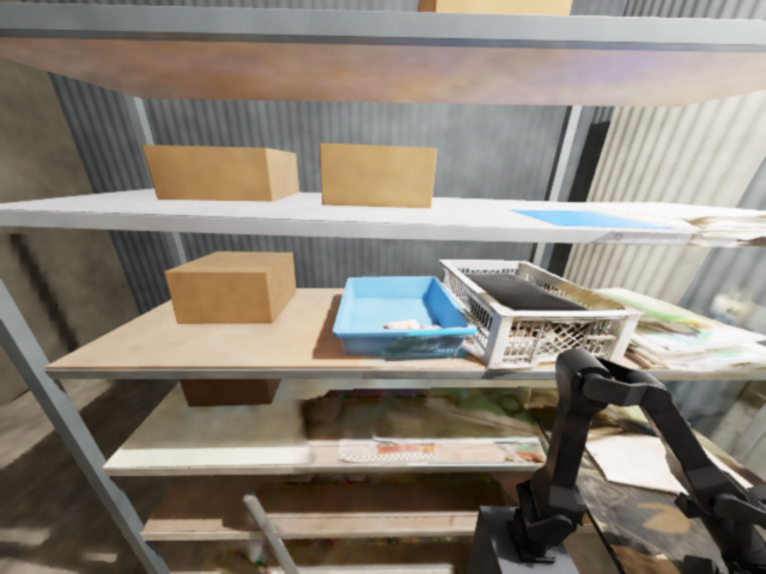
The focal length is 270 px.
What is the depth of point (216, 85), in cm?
72.1
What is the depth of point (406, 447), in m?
0.795
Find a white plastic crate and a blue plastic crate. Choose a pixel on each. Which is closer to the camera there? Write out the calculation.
White plastic crate: pixel (621, 339), depth: about 64.1 cm
Blue plastic crate: pixel (419, 292), depth: about 102.5 cm
Depths: 64.1 < 102.5
Answer: white plastic crate
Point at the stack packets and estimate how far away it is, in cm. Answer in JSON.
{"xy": [684, 366], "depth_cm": 61.6}
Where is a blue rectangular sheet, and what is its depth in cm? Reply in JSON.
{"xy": [588, 223], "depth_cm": 56.8}
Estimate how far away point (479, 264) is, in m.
1.039
